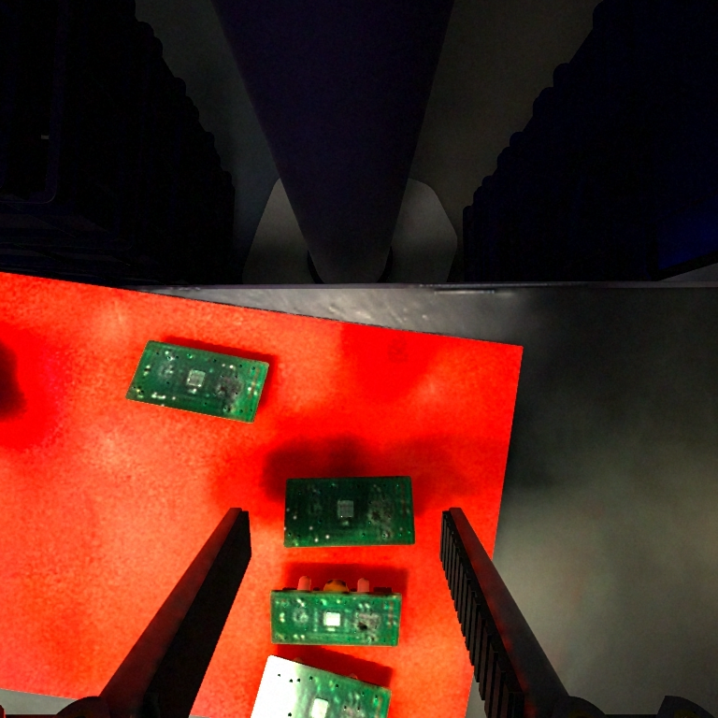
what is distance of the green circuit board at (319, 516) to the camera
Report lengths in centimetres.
It's 15.8 centimetres away.

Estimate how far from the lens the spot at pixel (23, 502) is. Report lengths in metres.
I'd say 0.172 metres.

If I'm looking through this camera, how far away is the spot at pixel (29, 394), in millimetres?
174 millimetres, roughly.

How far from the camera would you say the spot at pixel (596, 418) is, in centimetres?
It's roughly 17.9 centimetres from the lens.

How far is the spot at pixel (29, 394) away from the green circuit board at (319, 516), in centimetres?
Around 15.2 centimetres.

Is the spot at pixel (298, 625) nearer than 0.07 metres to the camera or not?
No.

